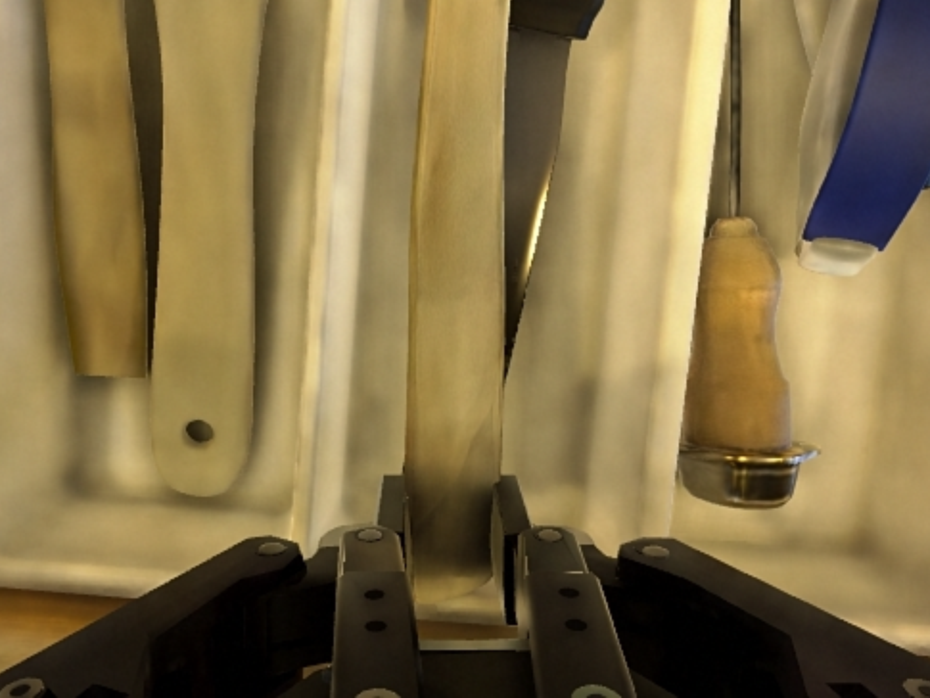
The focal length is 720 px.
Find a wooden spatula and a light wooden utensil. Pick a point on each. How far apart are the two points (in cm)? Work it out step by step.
Wooden spatula: pixel (102, 330), depth ≈ 22.3 cm
Light wooden utensil: pixel (465, 215), depth ≈ 16.7 cm
Gap across the image ≈ 11.3 cm
Depth gap = 22.3 - 16.7 = 5.6 cm
Distance = √(gap across the image² + depth gap²) = √(11.3² + 5.6²) = 12.6 cm
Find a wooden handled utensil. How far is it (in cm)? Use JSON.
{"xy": [746, 384], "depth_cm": 20.7}
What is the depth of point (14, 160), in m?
0.196
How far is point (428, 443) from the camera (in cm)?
16.8
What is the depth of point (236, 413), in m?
0.227
